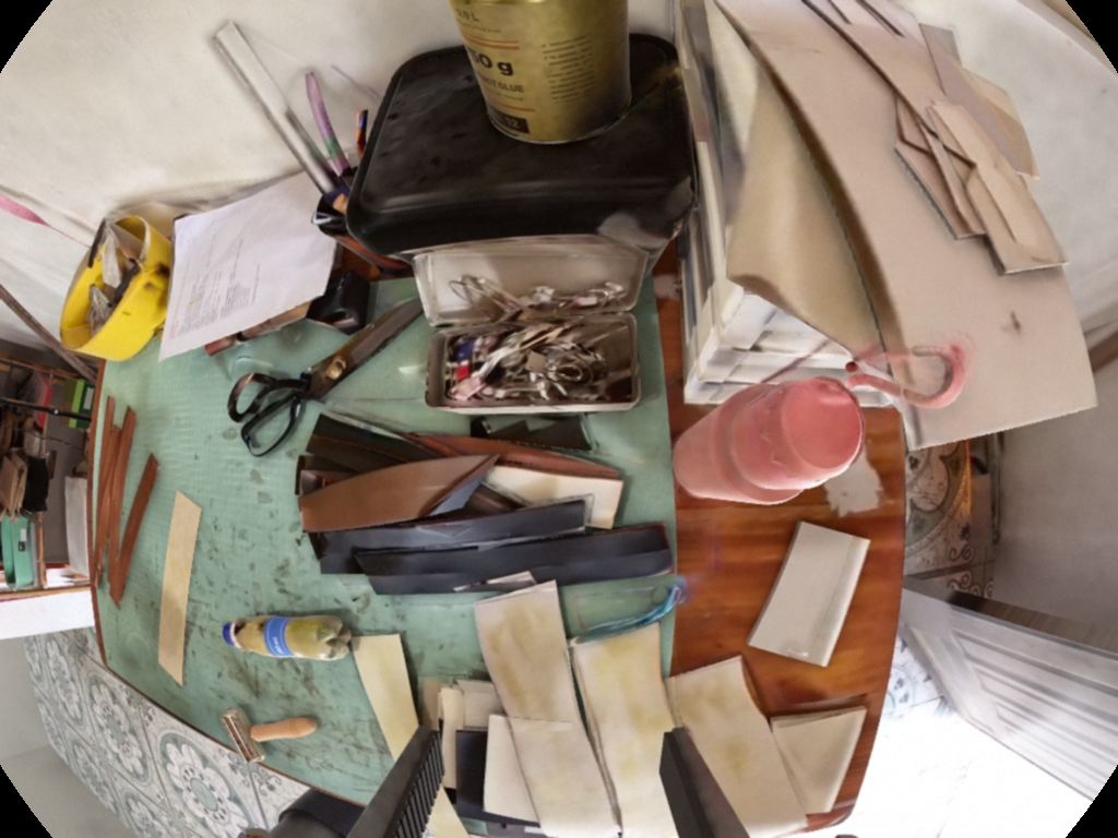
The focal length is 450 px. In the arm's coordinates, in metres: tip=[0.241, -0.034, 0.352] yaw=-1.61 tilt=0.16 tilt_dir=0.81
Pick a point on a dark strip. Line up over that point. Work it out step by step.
Dark strip: pixel (643, 548)
Where the gripper would land: (590, 588)
Offset right in the image ≈ 0.047 m
Offset up in the image ≈ 0.039 m
Image right, in the arm's axes = (cos(yaw), sin(yaw)) = (cos(-1.61), sin(-1.61)) = (-0.039, -0.999)
Image up, in the arm's axes = (-sin(yaw), cos(yaw)) = (0.999, -0.039)
Move = offset right · image right + offset up · image up = 0.047 · (-0.039, -0.999) + 0.039 · (0.999, -0.039) = (0.037, -0.048) m
Target = tip + move = (0.241, -0.034) + (0.037, -0.048) = (0.278, -0.082) m
Distance to move = √(0.037² + (-0.048)²) = 0.061 m
Lined up to begin with (within 0.02 m)? 0.061 ≥ 0.02, so no
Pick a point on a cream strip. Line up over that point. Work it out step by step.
Cream strip: pixel (557, 768)
Where the gripper would land: (590, 588)
Offset right in the image ≈ -0.027 m
Offset up in the image ≈ -0.177 m
Image right, in the arm's axes = (cos(yaw), sin(yaw)) = (cos(-1.61), sin(-1.61)) = (-0.039, -0.999)
Image up, in the arm's axes = (-sin(yaw), cos(yaw)) = (0.999, -0.039)
Move = offset right · image right + offset up · image up = -0.027 · (-0.039, -0.999) + (-0.177) · (0.999, -0.039) = (-0.176, 0.034) m
Target = tip + move = (0.241, -0.034) + (-0.176, 0.034) = (0.065, 0.000) m
Distance to move = √((-0.176)² + 0.034²) = 0.179 m
Lined up to begin with (within 0.02 m)? 0.179 ≥ 0.02, so no
